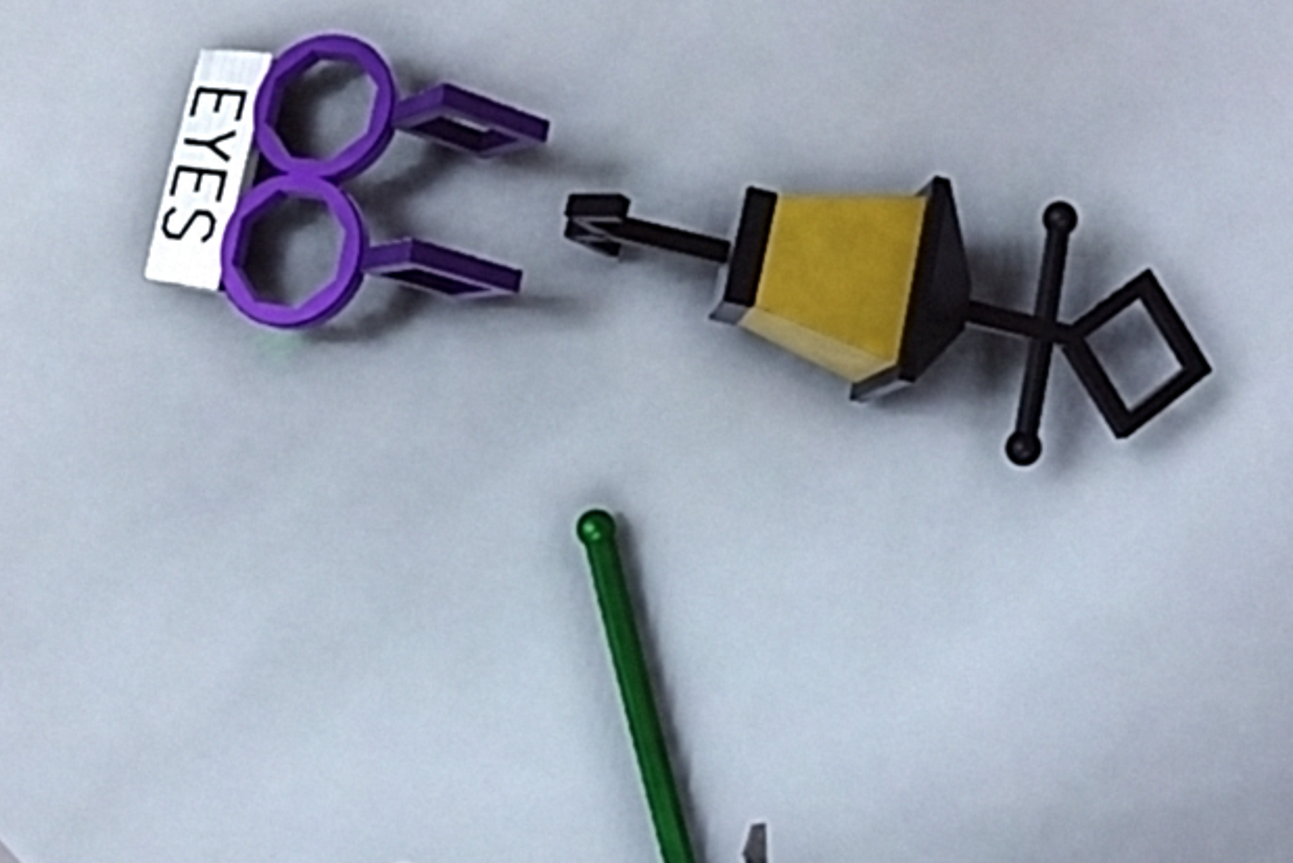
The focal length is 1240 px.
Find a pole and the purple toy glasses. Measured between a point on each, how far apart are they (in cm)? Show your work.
Pole: pixel (673, 849), depth ≈ 15.1 cm
Purple toy glasses: pixel (205, 197), depth ≈ 16.2 cm
Difference across the image ≈ 10.7 cm
Depth difference = 16.2 - 15.1 = 1.1 cm
Total distance = √(difference across the image² + depth difference²) = √(10.7² + 1.1²) = 10.8 cm
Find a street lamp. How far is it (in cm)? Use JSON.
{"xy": [890, 260], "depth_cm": 15.1}
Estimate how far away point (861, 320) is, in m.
0.15
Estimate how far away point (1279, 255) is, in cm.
18.4
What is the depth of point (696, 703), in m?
0.16
